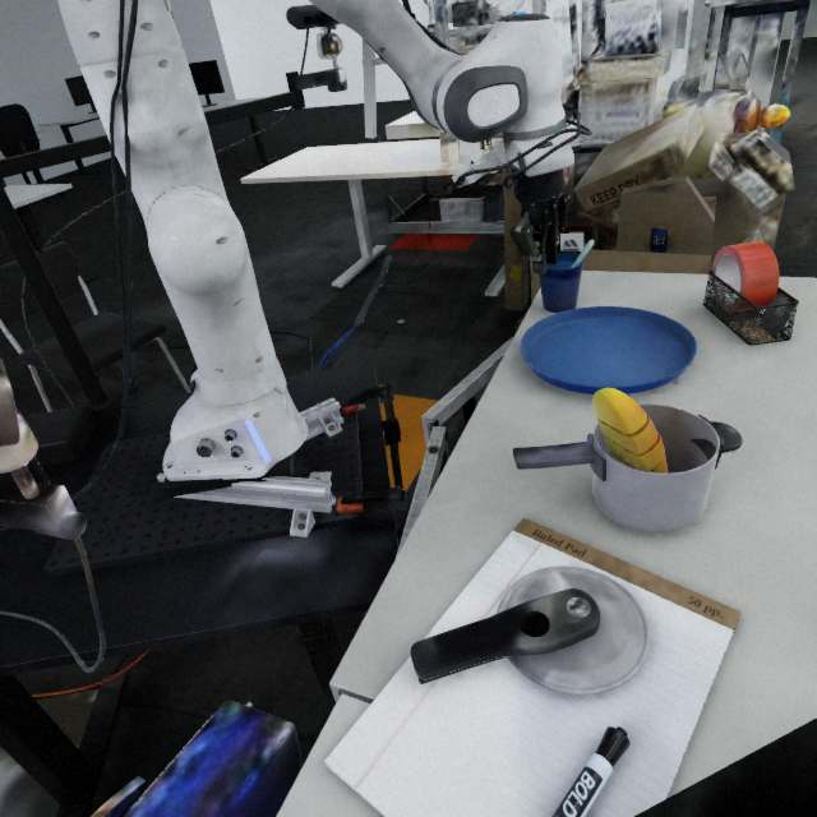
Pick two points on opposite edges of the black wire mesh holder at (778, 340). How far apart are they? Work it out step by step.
Actual size ≈ 15.1 cm
Edges: (703, 300), (793, 324)
Size in the image = √((793 - 703)² + (324 - 300)²) = 93 px
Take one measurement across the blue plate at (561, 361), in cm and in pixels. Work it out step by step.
Actual size ≈ 25.0 cm
Edges: (520, 350), (696, 350)
Size in the image = 696 - 520 = 176 px
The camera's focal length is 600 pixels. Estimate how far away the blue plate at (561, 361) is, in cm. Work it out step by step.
Depth = focal length × actual size / size in the image = 600 × 25.0 / 176 = 85.2 cm
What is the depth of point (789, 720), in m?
0.453
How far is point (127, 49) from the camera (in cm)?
58.6
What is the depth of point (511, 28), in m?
0.745
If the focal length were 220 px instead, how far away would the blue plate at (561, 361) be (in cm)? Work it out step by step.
Depth = focal length × actual size / size in the image = 220 × 25.0 / 176 = 31.2 cm
